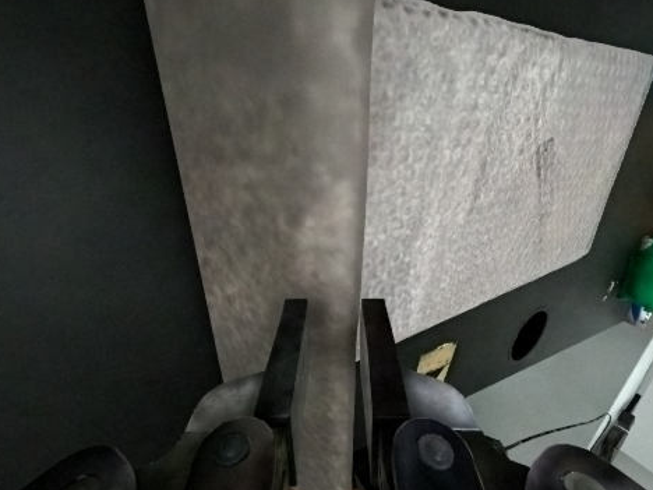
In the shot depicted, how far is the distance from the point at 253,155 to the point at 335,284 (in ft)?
0.13

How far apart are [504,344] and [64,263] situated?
1.305 feet

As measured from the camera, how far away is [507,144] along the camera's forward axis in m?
0.21

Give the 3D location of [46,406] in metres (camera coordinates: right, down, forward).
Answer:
(-0.117, 0.069, 0.134)

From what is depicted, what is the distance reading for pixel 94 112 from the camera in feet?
0.36

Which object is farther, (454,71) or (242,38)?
(454,71)

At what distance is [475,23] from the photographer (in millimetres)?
166

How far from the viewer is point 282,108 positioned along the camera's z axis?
0.07 meters

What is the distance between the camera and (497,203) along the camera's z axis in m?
0.23

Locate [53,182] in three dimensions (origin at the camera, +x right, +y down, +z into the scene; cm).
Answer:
(-9.3, -2.1, 11.0)

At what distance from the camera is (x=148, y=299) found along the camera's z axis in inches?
5.45

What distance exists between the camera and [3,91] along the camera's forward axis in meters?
0.10

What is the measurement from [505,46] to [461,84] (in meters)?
0.04

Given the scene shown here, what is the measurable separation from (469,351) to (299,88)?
321 millimetres

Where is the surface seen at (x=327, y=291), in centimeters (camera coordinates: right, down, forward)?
(0.1, 1.3, 8.4)

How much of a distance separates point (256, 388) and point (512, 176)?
24.5cm

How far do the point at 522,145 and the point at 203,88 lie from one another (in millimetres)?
229

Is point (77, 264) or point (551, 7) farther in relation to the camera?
point (551, 7)

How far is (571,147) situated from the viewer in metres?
0.26

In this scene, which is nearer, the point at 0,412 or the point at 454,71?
the point at 0,412

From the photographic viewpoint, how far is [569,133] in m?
0.25

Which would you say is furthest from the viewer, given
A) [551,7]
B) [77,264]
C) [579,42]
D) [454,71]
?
[579,42]

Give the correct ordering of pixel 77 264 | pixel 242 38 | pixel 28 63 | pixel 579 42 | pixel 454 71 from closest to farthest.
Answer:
pixel 242 38, pixel 28 63, pixel 77 264, pixel 454 71, pixel 579 42
